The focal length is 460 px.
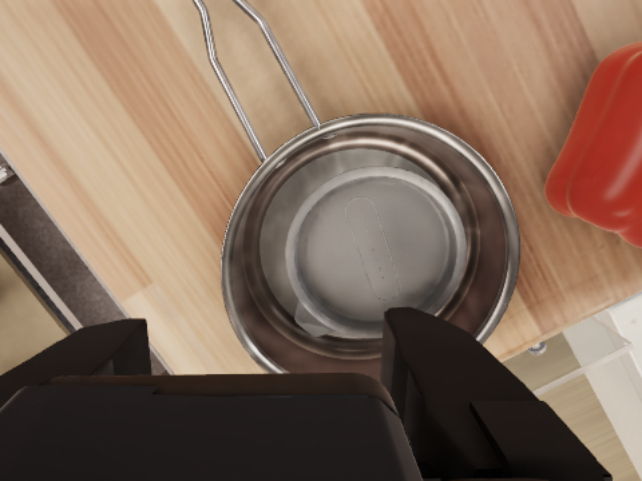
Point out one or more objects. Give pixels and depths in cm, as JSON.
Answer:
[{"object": "red bell pepper", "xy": [623, 159], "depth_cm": 14.2}]

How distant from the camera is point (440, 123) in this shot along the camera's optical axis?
173 mm

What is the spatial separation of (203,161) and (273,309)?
0.211 feet

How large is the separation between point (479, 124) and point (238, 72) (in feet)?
0.293

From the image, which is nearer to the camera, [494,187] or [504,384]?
[504,384]

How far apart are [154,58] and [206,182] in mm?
47

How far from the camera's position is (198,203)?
0.176 meters

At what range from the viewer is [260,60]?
16.4 centimetres

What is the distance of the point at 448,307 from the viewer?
18.7 cm

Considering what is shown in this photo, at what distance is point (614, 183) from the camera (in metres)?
0.144

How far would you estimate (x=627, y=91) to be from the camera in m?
0.141

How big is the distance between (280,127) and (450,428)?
0.429 feet

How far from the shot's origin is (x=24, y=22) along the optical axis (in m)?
0.157

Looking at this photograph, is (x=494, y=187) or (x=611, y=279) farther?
(x=611, y=279)

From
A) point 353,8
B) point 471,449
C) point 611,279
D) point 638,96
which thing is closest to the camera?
point 471,449

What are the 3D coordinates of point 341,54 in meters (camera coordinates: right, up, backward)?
(0.007, 0.066, -0.165)

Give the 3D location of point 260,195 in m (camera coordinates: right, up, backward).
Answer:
(-0.023, 0.017, -0.173)

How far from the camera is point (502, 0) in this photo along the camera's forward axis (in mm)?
163
